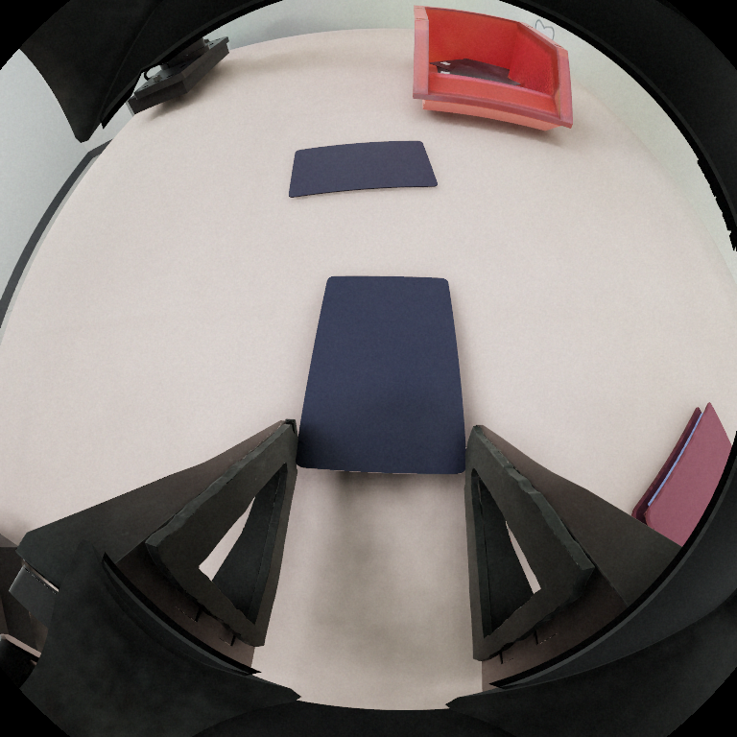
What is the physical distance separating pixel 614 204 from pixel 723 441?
0.170m

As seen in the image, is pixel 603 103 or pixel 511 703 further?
pixel 603 103

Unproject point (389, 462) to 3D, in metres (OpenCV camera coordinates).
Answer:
(0.006, 0.029, 0.097)

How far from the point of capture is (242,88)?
0.821ft

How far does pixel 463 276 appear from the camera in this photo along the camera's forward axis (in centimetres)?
14.3

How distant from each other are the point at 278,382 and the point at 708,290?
0.953ft

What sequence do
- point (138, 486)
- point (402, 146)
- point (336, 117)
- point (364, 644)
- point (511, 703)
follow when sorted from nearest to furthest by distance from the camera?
point (511, 703)
point (364, 644)
point (138, 486)
point (402, 146)
point (336, 117)

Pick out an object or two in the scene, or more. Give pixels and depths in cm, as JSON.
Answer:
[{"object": "red-orange box", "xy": [539, 84], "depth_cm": 18.1}, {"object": "dark navy card", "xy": [364, 381], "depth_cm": 11.3}]

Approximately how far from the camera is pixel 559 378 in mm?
124

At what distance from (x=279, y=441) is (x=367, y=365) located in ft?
0.148

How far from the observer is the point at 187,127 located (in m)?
0.224

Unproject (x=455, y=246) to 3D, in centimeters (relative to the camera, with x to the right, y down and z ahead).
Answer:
(4.3, -6.0, 15.0)

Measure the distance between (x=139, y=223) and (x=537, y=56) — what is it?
14.15 inches

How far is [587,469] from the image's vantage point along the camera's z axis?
0.360 ft

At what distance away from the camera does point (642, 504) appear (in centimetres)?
9.8

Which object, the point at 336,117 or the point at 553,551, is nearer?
the point at 553,551

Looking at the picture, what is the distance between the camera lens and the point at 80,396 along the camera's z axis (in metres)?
0.130

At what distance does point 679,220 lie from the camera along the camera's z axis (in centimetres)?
16.4
